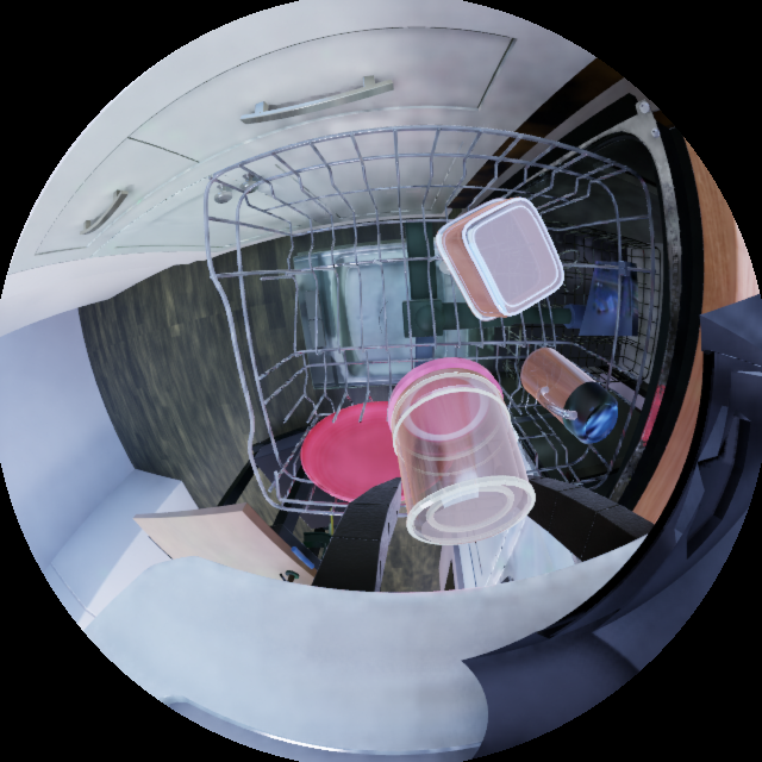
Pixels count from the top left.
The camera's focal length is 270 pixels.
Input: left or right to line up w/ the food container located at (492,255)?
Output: right
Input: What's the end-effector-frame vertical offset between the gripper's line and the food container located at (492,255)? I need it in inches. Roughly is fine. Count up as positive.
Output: 7
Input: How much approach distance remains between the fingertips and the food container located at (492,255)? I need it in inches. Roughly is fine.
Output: 3
